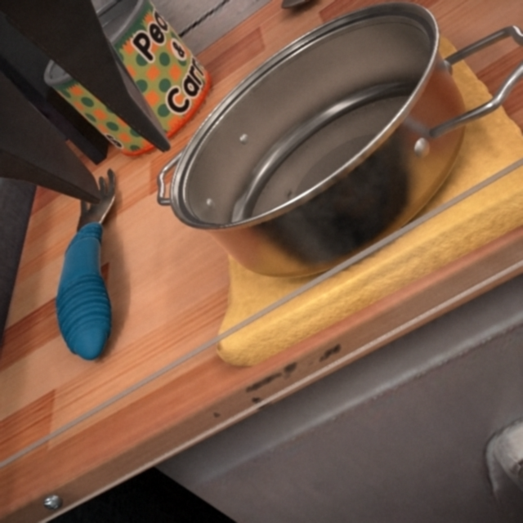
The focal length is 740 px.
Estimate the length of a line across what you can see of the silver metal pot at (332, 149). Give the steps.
Actual span ≈ 9.4 cm
Edges: (232, 257), (436, 20)
Span in pixels = √((436 - 232)² + (257 - 20)²) = 313 px
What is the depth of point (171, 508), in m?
0.422
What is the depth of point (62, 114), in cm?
40.8
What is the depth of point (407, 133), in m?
0.203
